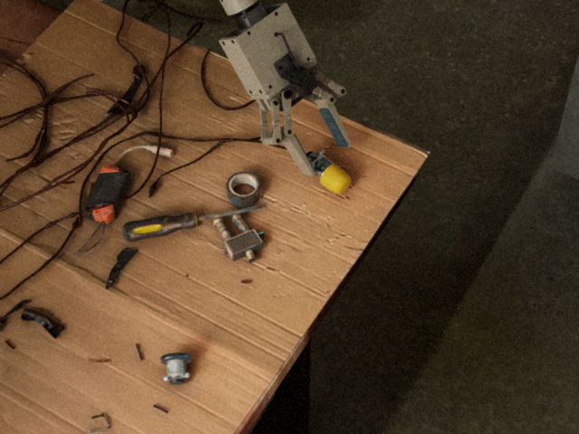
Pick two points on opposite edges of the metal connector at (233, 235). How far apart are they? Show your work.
Real size: about 6.3 cm
Edges: (213, 222), (256, 252)
Size in the image = sqrt((256 - 213)^2 + (252 - 222)^2) = 52 px
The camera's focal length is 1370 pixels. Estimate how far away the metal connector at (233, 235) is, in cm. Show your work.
Depth = focal length * real size / size in the image = 1370 * 6.3 / 52 = 166.0 cm
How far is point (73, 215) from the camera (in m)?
1.62
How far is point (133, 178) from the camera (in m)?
1.68
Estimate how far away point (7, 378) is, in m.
1.51
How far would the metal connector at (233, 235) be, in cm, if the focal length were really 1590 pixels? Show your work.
Depth = focal length * real size / size in the image = 1590 * 6.3 / 52 = 192.6 cm
